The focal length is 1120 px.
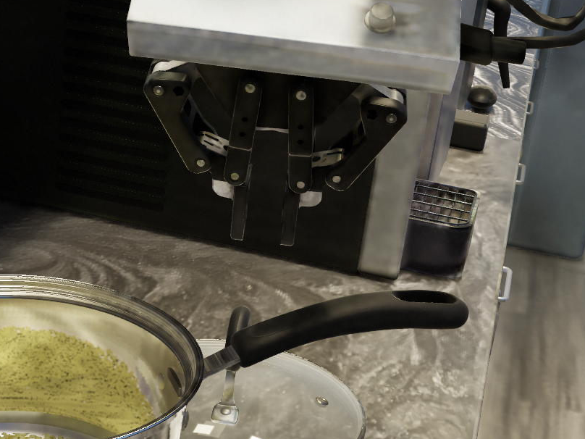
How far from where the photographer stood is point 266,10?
44.6cm

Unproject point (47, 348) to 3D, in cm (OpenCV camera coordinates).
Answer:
(-13.5, 7.1, 61.7)

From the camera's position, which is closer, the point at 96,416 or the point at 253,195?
the point at 96,416

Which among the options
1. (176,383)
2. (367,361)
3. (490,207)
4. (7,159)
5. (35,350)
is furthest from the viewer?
(490,207)

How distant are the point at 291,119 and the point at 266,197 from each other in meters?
0.38

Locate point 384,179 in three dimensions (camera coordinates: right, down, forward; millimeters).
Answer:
(74, -32, 904)

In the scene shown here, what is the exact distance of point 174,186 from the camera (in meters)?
0.95

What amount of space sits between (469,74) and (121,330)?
0.91 m

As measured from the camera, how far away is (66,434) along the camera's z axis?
2.055 ft

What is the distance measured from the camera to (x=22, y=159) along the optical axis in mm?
974

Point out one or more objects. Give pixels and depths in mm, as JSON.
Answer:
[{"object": "drip tray grid", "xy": [474, 201], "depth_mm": 1010}]

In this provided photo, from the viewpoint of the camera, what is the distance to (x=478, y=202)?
1012 millimetres

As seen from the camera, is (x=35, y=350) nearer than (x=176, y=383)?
No

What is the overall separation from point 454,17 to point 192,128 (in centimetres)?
19.3

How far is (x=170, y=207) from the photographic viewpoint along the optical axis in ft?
3.13

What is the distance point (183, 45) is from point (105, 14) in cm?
49.0

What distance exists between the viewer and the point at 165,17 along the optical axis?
44.1cm

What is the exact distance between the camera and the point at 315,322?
0.57 metres
